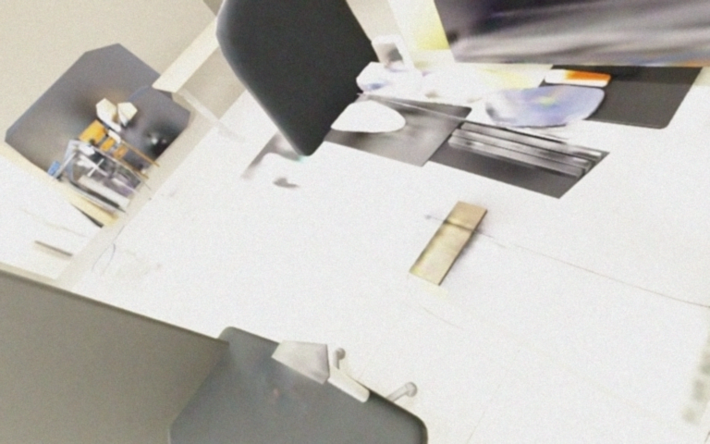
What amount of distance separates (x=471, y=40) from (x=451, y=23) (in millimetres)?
60

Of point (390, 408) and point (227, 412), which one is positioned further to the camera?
point (227, 412)

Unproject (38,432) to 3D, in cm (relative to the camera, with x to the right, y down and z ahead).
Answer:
(-83.2, 55.3, 85.1)

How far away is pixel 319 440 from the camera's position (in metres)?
0.836

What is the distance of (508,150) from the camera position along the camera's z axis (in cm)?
68.4

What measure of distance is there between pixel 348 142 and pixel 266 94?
0.889ft

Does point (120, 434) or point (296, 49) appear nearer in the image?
point (296, 49)

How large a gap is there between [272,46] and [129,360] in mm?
981

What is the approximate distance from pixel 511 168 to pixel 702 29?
32.3cm

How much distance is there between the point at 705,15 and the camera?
1.525 ft

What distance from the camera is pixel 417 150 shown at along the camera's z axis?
0.833 meters

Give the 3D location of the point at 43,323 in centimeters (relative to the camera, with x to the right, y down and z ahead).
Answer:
(-75.0, 24.4, 78.1)

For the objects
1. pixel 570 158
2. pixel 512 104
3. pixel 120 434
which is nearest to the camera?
pixel 570 158

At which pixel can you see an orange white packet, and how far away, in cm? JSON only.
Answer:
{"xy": [581, 78], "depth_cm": 68.3}

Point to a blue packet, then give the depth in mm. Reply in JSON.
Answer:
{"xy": [554, 101], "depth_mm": 688}

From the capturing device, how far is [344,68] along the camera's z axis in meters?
1.038

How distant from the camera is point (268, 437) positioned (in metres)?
0.911

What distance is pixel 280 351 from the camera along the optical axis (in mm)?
744

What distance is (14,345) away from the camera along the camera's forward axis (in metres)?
0.757
